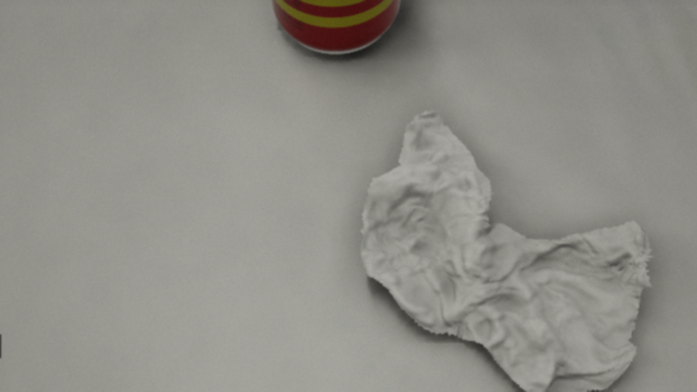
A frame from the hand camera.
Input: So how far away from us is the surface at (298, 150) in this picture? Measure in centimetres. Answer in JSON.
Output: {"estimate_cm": 33.4}
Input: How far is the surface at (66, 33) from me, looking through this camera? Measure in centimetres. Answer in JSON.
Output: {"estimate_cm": 36.5}
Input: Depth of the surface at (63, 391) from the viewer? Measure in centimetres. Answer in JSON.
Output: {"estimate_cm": 29.1}
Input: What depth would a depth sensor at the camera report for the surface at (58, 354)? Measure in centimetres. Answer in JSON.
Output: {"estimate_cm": 29.7}
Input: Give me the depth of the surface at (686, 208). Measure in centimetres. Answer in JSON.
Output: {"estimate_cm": 31.9}
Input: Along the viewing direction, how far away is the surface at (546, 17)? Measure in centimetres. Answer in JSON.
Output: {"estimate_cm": 36.3}
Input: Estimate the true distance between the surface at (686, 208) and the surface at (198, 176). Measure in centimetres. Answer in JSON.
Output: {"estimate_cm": 19.5}
